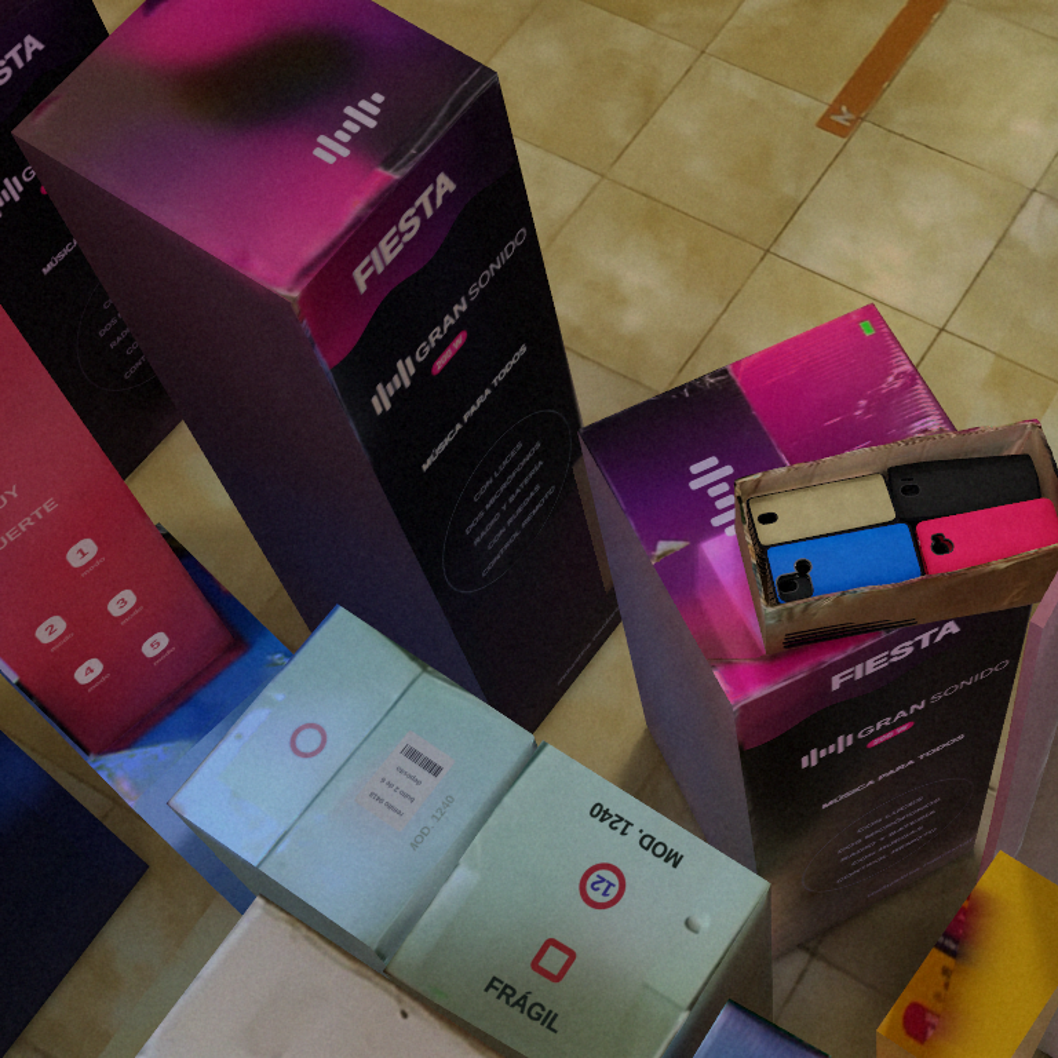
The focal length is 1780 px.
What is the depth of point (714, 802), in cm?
259.6
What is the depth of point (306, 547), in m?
2.659
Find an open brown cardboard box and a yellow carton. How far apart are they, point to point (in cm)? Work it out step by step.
Open brown cardboard box: at (1015, 580), depth ≈ 196.6 cm
Yellow carton: at (1020, 927), depth ≈ 153.5 cm
Offset in the image plane ≈ 29.5 cm
Depth offset = 196.6 − 153.5 = 43.1 cm
Distance = √(offset in the image plane² + depth offset²) = √(29.5² + 43.1²) = 52.2 cm
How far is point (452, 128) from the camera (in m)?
1.932
